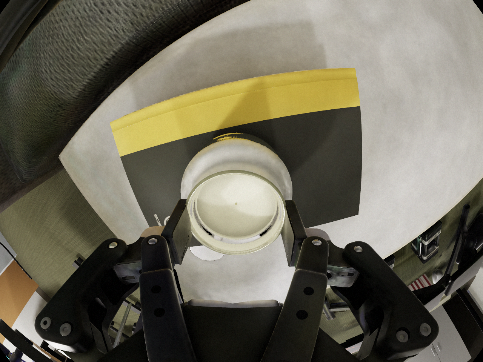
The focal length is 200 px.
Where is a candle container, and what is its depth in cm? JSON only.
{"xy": [235, 175], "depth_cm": 12.3}
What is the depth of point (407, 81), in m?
0.21
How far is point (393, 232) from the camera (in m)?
0.33
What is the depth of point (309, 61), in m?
0.22
